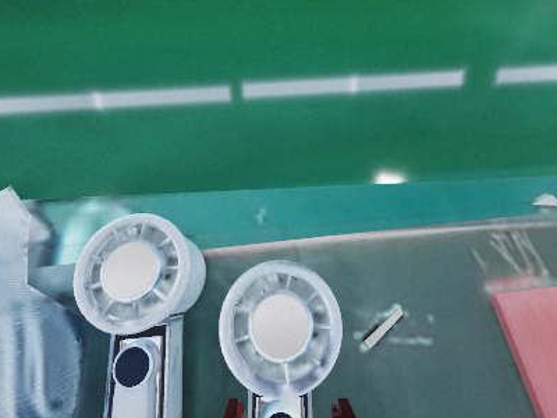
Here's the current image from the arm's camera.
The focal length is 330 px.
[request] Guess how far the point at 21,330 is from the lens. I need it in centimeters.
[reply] 17.6 centimeters
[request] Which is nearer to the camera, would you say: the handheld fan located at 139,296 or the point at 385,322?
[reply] The handheld fan located at 139,296
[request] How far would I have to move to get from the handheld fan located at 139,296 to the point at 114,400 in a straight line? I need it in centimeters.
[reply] 4.5 centimeters
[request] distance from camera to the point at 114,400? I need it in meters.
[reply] 0.162 meters
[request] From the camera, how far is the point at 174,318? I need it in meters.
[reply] 0.184 meters
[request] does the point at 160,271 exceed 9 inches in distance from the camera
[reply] No
